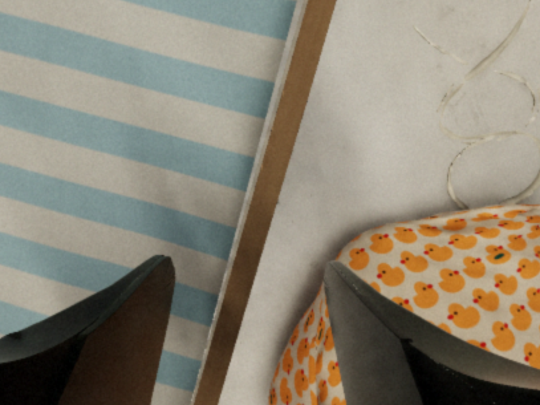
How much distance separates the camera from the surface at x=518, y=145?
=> 29.8 cm.
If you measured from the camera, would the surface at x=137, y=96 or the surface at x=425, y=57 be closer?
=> The surface at x=137, y=96.
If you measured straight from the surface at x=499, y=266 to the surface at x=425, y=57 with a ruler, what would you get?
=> 16.2 cm.
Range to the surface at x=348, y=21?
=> 27.3 cm.
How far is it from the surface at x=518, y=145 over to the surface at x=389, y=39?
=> 13.4 cm.
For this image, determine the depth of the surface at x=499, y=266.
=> 26.1 cm.
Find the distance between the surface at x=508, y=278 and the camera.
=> 26.0 cm.
